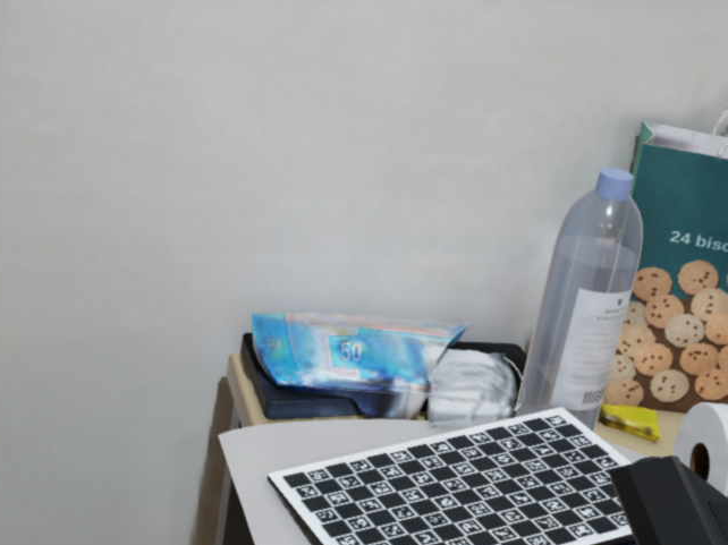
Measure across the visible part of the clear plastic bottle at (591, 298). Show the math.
Real size ≈ 7.7 cm
Edges: (544, 286), (626, 307)
Apparent size = √((626 − 544)² + (307 − 286)²) = 85 px
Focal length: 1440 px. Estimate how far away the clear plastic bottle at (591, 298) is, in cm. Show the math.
Distance from the camera = focal length × real size ÷ apparent size = 1440 × 7.7 ÷ 85 = 130.4 cm
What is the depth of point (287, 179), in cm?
142.1
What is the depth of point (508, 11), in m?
1.385
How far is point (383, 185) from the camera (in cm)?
144.3
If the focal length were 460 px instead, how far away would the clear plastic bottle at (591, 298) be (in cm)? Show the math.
Distance from the camera = focal length × real size ÷ apparent size = 460 × 7.7 ÷ 85 = 41.7 cm
